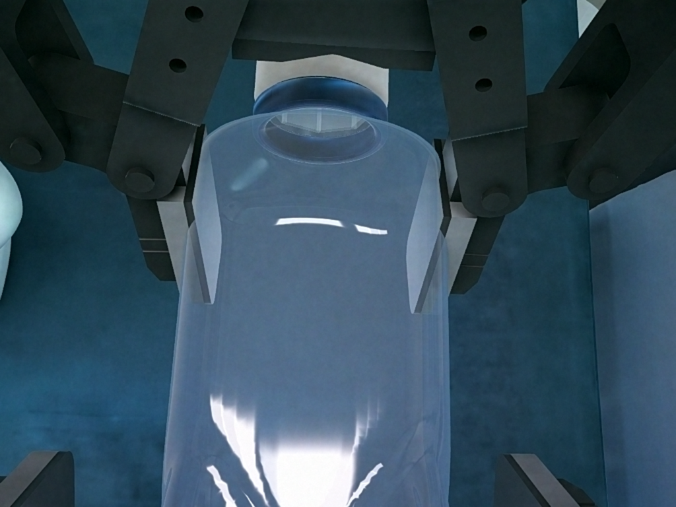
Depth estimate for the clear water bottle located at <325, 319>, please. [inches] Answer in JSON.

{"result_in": 4.8}

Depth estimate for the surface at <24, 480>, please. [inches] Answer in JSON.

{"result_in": 4.7}

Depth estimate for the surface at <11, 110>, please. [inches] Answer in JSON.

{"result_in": 4.4}

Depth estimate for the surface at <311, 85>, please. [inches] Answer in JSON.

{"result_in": 5.9}

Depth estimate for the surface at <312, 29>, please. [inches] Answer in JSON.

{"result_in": 4.0}

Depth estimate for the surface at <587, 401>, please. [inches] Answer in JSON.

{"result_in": 14.1}

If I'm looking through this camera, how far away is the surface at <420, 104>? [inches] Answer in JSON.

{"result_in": 16.0}

